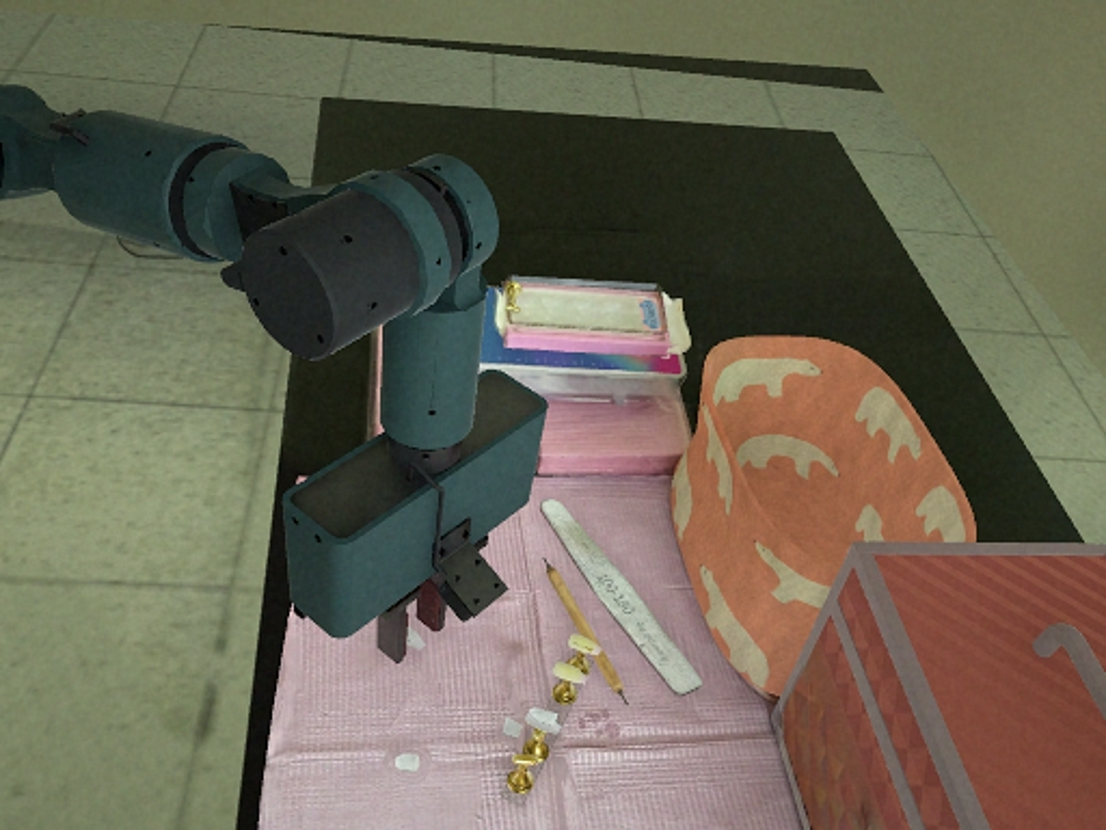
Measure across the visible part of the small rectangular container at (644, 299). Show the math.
Real span ≈ 11.5 cm
Edges: (516, 299), (665, 309)
Span in the image = sqrt((665 - 516)^2 + (309 - 299)^2) = 149 px
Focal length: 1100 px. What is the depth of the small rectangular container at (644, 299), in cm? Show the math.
Depth = focal length * real span / span in the image = 1100 * 11.5 / 149 = 84.9 cm
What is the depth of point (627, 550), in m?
0.76
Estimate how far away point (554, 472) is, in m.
0.81
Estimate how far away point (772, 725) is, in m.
0.67
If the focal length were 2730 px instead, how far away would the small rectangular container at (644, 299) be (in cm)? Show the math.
Depth = focal length * real span / span in the image = 2730 * 11.5 / 149 = 210.7 cm
